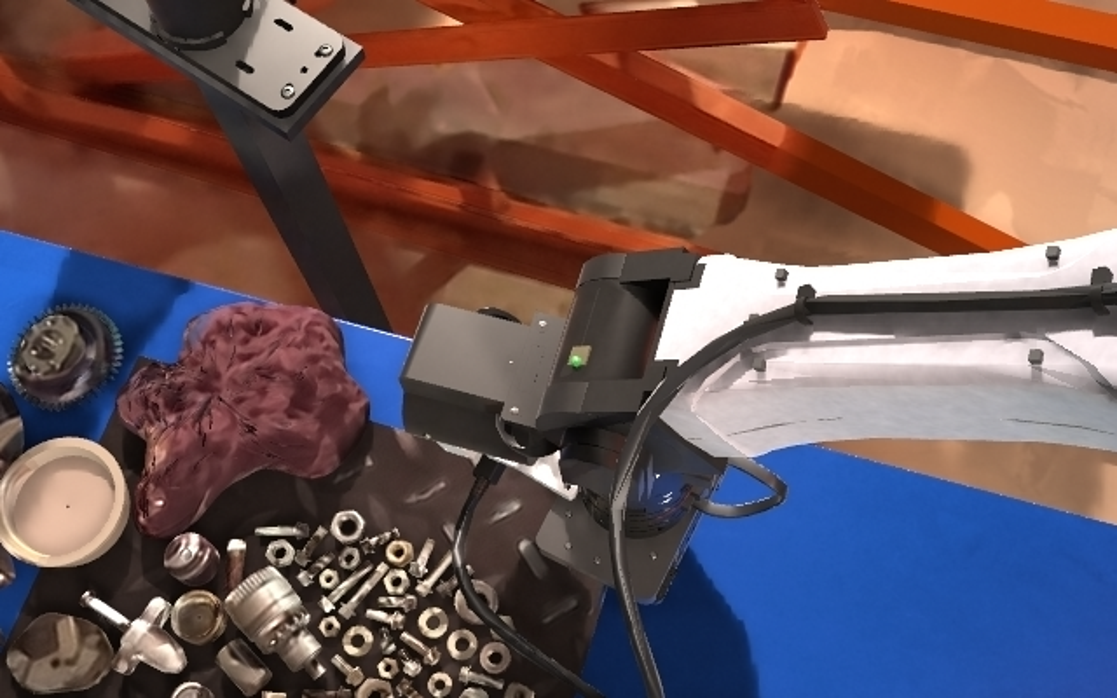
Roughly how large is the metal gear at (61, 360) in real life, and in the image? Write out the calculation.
Physical span ≈ 7.0 cm
Edge pixels: (24, 398), (107, 315)
Apparent span = √((107 - 24)² + (398 - 315)²) = 117 px
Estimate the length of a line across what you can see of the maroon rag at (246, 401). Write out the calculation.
Physical span ≈ 12.1 cm
Edge pixels: (146, 442), (345, 361)
Apparent span = √((345 - 146)² + (442 - 361)²) = 215 px
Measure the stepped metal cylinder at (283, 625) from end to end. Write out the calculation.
Physical span ≈ 5.8 cm
Edge pixels: (240, 582), (315, 657)
Apparent span = √((315 - 240)² + (657 - 582)²) = 106 px
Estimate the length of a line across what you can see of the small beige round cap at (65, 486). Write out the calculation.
Physical span ≈ 7.6 cm
Edge pixels: (65, 438), (65, 567)
Apparent span = 567 - 438 = 129 px
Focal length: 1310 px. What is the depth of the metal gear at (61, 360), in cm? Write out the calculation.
Distance = focal length × physical span / apparent span = 1310 × 7.0 / 117 = 78.4 cm
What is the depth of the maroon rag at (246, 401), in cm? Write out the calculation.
Distance = focal length × physical span / apparent span = 1310 × 12.1 / 215 = 73.7 cm
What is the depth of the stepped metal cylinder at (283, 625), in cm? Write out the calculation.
Distance = focal length × physical span / apparent span = 1310 × 5.8 / 106 = 71.7 cm
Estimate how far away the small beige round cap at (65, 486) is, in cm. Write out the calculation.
Distance = focal length × physical span / apparent span = 1310 × 7.6 / 129 = 77.2 cm
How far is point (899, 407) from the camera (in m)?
0.414
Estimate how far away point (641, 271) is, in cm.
48.6
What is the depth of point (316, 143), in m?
1.938
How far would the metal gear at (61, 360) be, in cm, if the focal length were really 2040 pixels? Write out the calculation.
Distance = focal length × physical span / apparent span = 2040 × 7.0 / 117 = 122.1 cm
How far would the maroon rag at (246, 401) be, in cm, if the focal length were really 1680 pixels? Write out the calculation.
Distance = focal length × physical span / apparent span = 1680 × 12.1 / 215 = 94.5 cm
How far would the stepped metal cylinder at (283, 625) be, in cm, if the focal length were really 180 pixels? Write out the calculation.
Distance = focal length × physical span / apparent span = 180 × 5.8 / 106 = 9.8 cm
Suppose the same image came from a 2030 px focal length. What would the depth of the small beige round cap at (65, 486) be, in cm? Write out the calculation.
Distance = focal length × physical span / apparent span = 2030 × 7.6 / 129 = 119.6 cm
